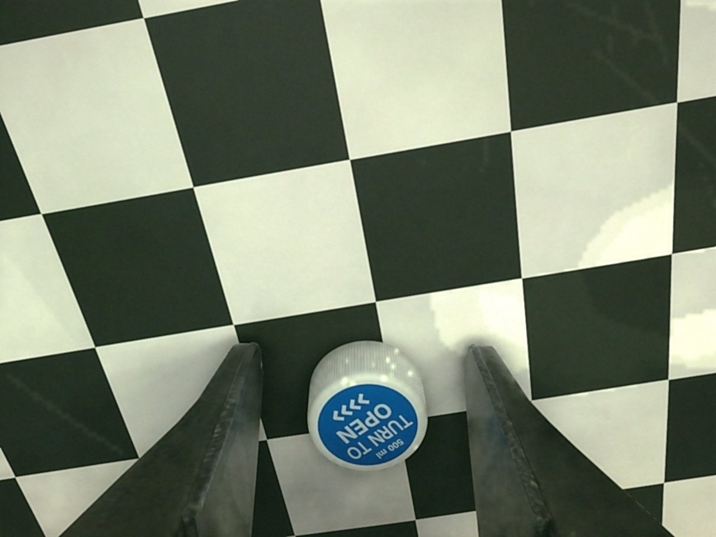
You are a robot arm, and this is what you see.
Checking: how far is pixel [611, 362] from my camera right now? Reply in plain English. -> 16.4 centimeters.
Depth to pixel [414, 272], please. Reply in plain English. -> Roughly 15.4 centimeters from the viewpoint.
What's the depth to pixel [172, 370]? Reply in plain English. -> Looks like 16.4 centimeters.
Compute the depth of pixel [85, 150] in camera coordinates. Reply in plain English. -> Approximately 14.0 centimeters.
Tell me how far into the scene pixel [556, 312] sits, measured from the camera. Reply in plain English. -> Maybe 15.8 centimeters.
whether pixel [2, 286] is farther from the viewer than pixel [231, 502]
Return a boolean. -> True
